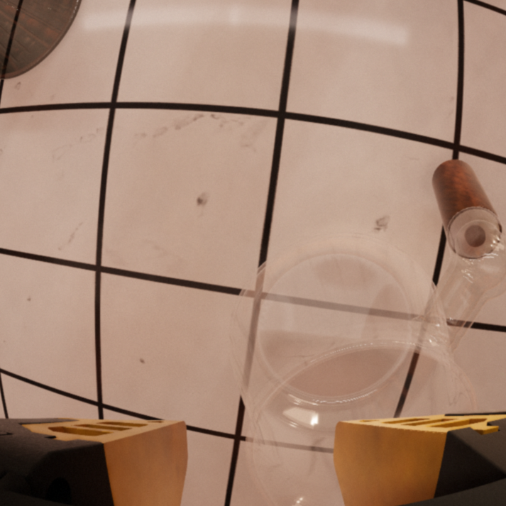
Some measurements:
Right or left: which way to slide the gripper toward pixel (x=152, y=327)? Left
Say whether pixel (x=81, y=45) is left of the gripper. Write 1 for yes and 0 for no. 1
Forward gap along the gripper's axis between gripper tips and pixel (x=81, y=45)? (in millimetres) 91 millimetres
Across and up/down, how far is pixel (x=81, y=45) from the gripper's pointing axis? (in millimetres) 110 millimetres to the left, then 192 millimetres up
